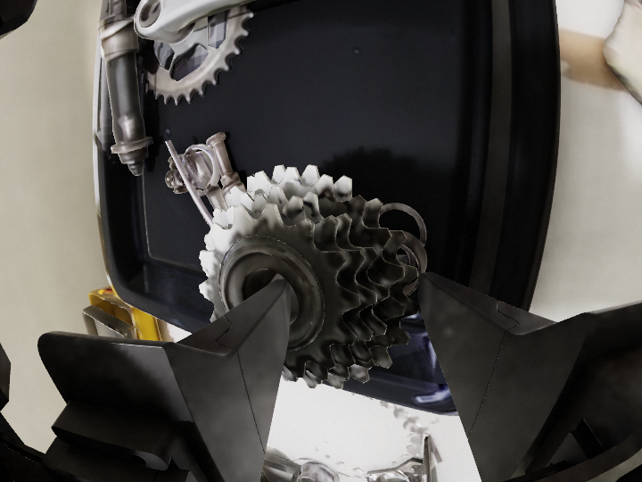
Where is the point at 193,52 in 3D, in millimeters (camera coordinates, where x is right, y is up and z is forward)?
(-88, 131, 190)

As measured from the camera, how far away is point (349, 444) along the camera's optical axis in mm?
229

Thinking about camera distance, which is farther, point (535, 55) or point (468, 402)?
point (535, 55)

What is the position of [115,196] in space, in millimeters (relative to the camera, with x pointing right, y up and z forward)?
(-170, 37, 233)

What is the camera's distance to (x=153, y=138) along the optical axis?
0.731 ft

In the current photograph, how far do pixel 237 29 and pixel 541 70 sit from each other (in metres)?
0.170

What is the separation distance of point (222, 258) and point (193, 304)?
12.7 cm

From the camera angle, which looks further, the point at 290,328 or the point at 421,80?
the point at 421,80

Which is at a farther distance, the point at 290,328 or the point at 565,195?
the point at 565,195

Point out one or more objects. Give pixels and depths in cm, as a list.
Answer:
- silver crankset (167, 21): 15.6 cm
- metal bicycle component (112, 42): 16.7 cm
- grey freewheel cassette (296, 213): 10.3 cm

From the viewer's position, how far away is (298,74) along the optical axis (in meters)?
0.166

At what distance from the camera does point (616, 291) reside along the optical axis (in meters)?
0.127

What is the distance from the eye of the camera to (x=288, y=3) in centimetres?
15.6

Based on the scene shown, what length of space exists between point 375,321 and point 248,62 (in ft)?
0.544

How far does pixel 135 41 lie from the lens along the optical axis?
0.180 meters

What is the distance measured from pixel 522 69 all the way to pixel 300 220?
0.107 m

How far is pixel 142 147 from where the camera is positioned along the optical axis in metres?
0.204

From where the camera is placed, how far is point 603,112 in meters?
0.111
